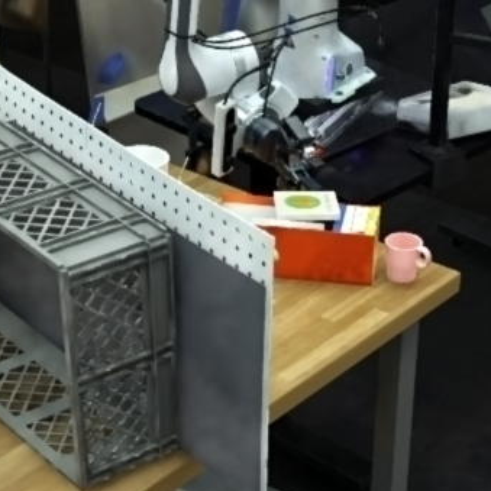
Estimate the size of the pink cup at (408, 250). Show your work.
True size: about 8.2 cm
Opposite edges: (408, 233), (408, 282)
Size in the image = 282 - 233 = 49 px
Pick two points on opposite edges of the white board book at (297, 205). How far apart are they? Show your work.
True size: about 10.4 cm
Opposite edges: (275, 205), (338, 205)
Size in the image = 338 - 275 = 63 px
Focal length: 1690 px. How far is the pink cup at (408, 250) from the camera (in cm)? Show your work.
Distance from the camera = focal length * true size / size in the image = 1690 * 8.2 / 49 = 282.8 cm
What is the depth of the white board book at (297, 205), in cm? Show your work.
Distance from the camera = focal length * true size / size in the image = 1690 * 10.4 / 63 = 279.0 cm
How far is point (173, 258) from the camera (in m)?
2.181
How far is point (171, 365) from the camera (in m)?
2.255
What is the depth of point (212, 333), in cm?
216.6
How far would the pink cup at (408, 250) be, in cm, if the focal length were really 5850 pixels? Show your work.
Distance from the camera = focal length * true size / size in the image = 5850 * 8.2 / 49 = 979.0 cm
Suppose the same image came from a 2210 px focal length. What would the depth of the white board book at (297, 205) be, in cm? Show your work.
Distance from the camera = focal length * true size / size in the image = 2210 * 10.4 / 63 = 364.8 cm
